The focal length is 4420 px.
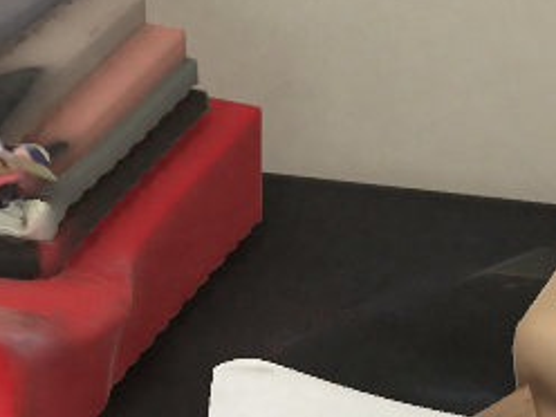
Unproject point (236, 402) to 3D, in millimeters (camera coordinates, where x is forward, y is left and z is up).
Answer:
(2675, 25, -117)

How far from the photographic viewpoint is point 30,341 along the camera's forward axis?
2.834 m

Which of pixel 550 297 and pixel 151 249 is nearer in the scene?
pixel 550 297

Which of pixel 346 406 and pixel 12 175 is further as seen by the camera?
pixel 12 175

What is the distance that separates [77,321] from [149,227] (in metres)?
0.153

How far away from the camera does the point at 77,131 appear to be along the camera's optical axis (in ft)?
9.819

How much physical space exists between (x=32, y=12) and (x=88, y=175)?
0.481 ft

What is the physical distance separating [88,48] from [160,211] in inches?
4.98

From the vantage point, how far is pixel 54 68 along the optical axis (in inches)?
118.76

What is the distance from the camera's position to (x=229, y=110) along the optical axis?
126.09 inches

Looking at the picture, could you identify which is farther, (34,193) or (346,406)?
(34,193)

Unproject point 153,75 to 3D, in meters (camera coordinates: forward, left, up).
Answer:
(3.111, 0.088, 0.094)

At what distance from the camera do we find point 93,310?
291.2 centimetres

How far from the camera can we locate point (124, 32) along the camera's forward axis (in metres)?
3.133

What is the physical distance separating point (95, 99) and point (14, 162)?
0.430ft

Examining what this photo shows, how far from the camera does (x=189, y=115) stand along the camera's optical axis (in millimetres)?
3146

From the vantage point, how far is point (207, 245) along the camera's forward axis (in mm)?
3142
